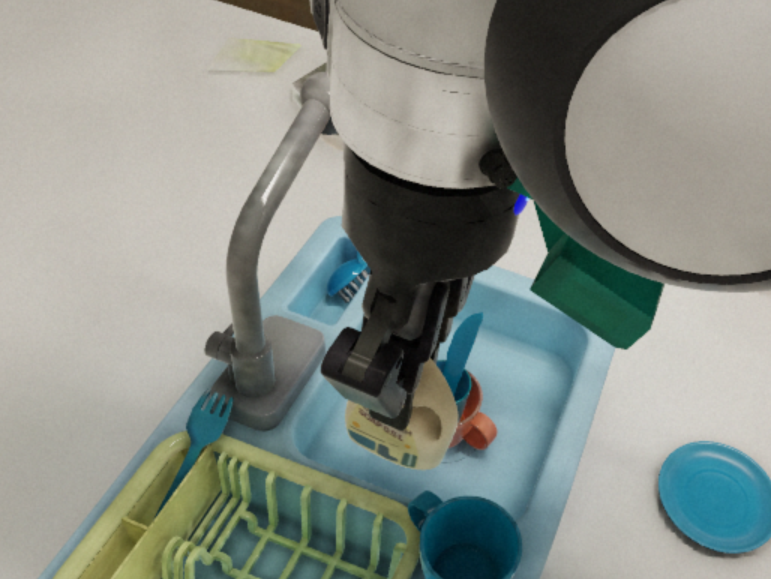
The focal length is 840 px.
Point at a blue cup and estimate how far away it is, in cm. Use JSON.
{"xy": [465, 531], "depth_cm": 51.5}
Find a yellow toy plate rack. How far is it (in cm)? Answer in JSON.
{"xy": [125, 564], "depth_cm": 48.2}
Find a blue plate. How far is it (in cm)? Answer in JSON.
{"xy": [695, 477], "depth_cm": 69.4}
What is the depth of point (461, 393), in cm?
64.3
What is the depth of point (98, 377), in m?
0.689
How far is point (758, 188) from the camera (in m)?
0.156
